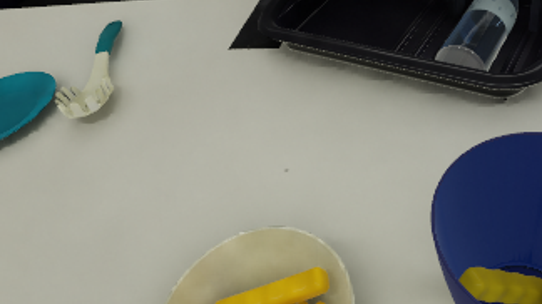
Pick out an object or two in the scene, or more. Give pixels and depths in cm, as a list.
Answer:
- water bottle [464,44]: 26.0 cm

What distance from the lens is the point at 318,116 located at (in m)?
0.312

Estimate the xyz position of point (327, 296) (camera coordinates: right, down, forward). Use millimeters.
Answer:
(28, 67, 209)

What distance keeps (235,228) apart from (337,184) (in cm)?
6.4

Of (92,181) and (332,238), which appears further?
(92,181)

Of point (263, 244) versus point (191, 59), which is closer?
point (263, 244)

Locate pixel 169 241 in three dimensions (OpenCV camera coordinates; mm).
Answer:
(-55, 51, 278)

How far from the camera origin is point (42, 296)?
28.0 centimetres

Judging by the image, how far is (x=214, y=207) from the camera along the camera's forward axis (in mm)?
284

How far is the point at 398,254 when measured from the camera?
0.733 ft

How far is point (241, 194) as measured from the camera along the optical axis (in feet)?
0.934

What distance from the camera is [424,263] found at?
0.216 meters

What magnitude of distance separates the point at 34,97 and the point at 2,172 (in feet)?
0.282

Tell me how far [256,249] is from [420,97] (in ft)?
0.517

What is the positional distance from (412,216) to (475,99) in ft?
0.339

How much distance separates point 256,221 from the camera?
0.877 ft

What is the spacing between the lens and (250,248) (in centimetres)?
22.0
